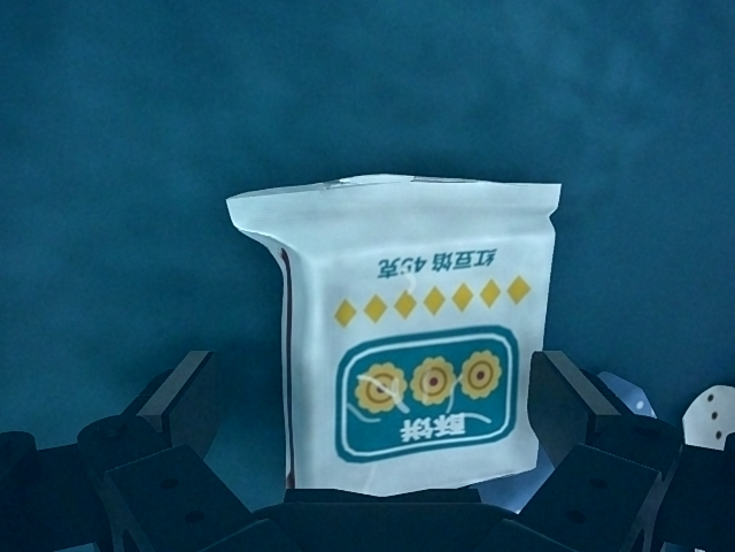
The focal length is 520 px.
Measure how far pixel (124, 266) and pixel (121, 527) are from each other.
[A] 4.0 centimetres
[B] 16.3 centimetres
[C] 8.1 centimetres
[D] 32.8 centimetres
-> [C]
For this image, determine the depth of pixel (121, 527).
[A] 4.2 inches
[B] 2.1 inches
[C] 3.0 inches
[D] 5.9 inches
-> [C]
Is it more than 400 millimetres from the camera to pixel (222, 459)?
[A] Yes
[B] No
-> [B]
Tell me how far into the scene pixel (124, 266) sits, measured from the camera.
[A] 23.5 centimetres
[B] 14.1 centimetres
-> [B]
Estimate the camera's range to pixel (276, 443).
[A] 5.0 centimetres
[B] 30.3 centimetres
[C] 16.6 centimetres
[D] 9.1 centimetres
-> [C]
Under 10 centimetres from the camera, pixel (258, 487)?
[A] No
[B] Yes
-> [A]
